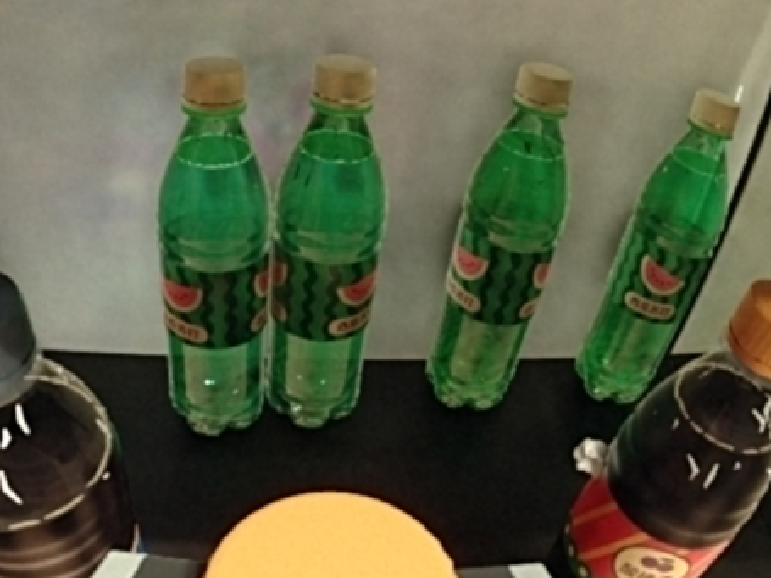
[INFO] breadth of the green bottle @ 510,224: 6 centimetres
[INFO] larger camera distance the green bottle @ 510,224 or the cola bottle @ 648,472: the green bottle
